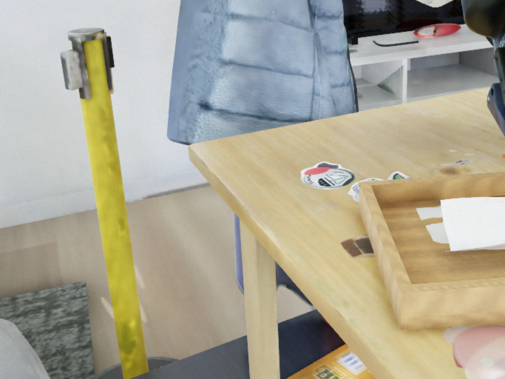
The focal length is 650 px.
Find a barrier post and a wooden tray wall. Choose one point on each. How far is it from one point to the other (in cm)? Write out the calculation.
Barrier post: at (89, 58), depth ≈ 129.5 cm
Wooden tray wall: at (456, 291), depth ≈ 36.8 cm
Offset across the image ≈ 56.1 cm
Depth offset = 129.5 - 36.8 = 92.7 cm
Total distance = sqrt(offset across the image^2 + depth offset^2) = sqrt(56.1^2 + 92.7^2) = 108.4 cm
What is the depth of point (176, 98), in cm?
99.0
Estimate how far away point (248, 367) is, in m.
1.17
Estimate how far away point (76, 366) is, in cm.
183.8
